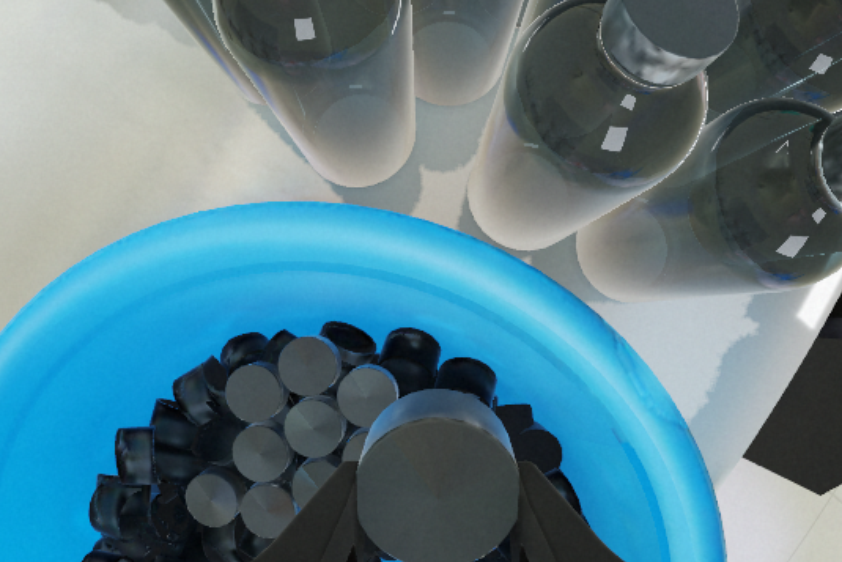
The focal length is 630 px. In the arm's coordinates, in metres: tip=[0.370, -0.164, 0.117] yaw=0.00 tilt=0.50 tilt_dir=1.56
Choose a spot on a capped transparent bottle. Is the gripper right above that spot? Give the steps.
Capped transparent bottle: at (312, 71)
Spot straight below the gripper: (432, 374)
Error right in the image: about -0.036 m
Error up in the image: about 0.101 m
Image right, in the arm's axes = (cos(yaw), sin(yaw)) = (cos(0.00), sin(0.00)) = (1.000, 0.000)
Image up, in the arm's axes = (-sin(yaw), cos(yaw)) = (0.000, 1.000)
Move = error right * image right + error up * image up = -0.036 * (1.000, 0.000) + 0.101 * (0.000, 1.000) = (-0.036, 0.101) m
Goal = tip + move = (0.370, -0.164) + (-0.036, 0.101) = (0.334, -0.063) m
Length of the move = sqrt((-0.036)^2 + 0.101^2) = 0.107 m
Lined up (within 0.02 m)? 0.107 >= 0.02, so no
